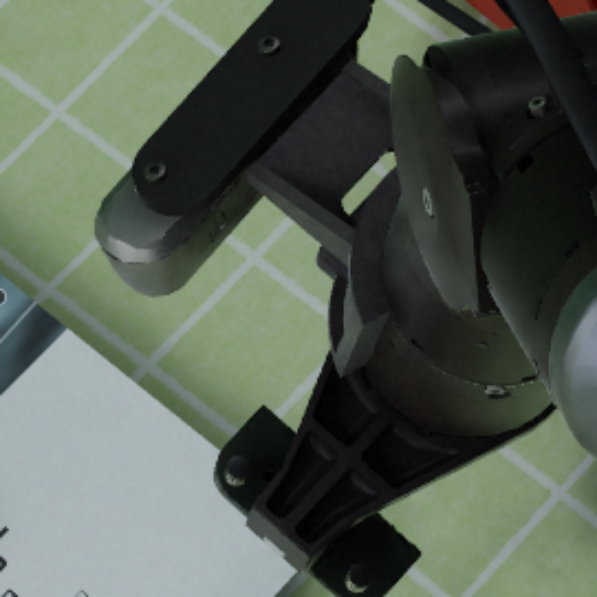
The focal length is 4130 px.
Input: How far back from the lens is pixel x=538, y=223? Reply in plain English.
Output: Measured from the camera, pixel x=538, y=223 is 85.4 centimeters away.
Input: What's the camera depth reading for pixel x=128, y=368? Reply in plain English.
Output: From the viewpoint of this photo, pixel x=128, y=368 is 122.0 centimeters away.
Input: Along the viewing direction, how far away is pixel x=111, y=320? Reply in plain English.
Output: Pixel x=111, y=320 lies at roughly 122.7 centimeters from the camera.
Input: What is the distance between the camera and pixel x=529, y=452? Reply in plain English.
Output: The range from the camera to pixel x=529, y=452 is 120.6 centimeters.
